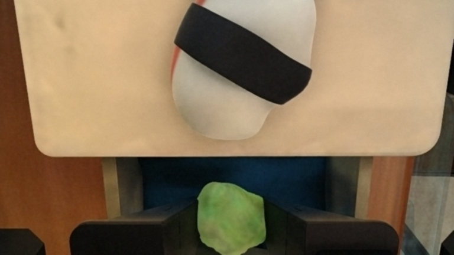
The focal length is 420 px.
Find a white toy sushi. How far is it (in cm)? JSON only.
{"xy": [242, 53], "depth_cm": 10.7}
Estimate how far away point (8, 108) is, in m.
0.258
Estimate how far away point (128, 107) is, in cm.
15.3
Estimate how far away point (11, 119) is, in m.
0.260
